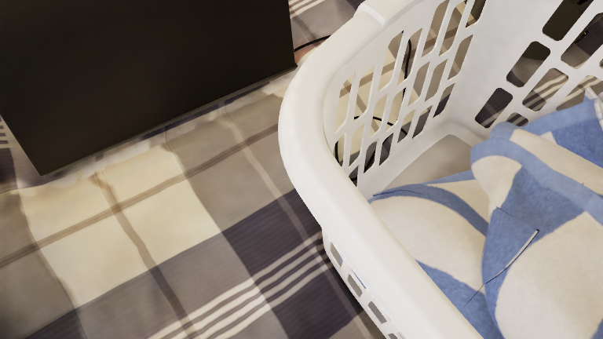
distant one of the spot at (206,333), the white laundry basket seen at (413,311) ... the spot at (206,333)
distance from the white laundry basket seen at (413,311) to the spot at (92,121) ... 398 millimeters
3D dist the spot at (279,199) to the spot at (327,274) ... 99 millimeters
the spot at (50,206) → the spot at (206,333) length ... 220 millimeters
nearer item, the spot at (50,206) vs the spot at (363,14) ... the spot at (363,14)
